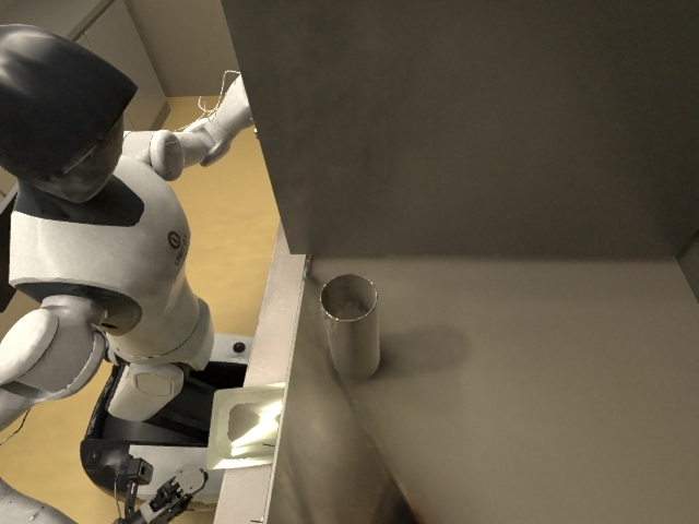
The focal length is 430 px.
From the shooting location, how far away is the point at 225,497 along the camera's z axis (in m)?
0.852

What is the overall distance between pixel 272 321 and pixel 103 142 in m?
0.604

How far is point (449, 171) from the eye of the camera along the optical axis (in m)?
0.413

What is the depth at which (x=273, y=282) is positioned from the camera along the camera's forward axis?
1.173 metres

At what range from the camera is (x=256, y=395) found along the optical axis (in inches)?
37.85

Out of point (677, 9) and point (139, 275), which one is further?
point (139, 275)

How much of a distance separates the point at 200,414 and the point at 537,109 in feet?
5.154

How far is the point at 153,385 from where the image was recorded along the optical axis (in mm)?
1178

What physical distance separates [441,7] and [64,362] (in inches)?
28.13

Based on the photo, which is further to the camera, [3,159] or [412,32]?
[3,159]

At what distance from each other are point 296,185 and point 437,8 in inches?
8.03

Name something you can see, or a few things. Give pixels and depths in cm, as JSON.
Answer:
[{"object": "grey metal cylinder", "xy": [344, 305], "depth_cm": 40.7}]

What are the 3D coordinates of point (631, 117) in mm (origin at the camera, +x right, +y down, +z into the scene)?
(233, -119, 357)

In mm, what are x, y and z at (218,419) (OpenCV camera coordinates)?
(-282, 341, 937)

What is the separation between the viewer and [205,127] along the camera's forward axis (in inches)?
47.19

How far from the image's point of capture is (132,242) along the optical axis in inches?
30.16

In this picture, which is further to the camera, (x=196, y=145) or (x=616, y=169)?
(x=196, y=145)

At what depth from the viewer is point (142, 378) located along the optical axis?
113.9 centimetres
